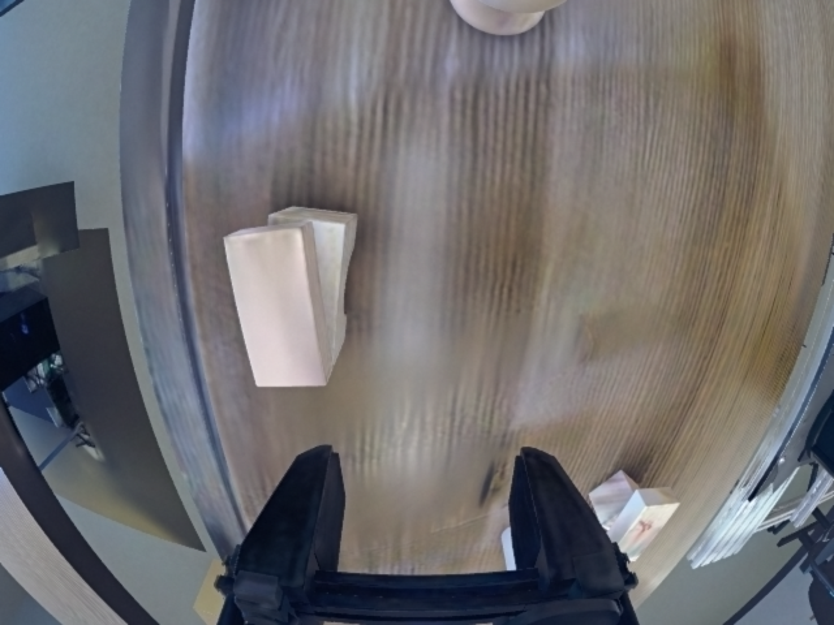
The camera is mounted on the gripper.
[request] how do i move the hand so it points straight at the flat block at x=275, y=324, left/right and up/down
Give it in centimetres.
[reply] It needs 5.2 centimetres to the left and 3.7 centimetres up.
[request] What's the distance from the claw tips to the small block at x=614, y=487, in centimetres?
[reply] It's 17.0 centimetres.
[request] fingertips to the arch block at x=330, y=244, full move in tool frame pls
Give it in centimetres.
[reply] Roughly 3.4 centimetres to the left, 6.2 centimetres up and 5.0 centimetres forward.
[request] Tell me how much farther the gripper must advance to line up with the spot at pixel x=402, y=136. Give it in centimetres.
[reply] 7.9 centimetres or so.
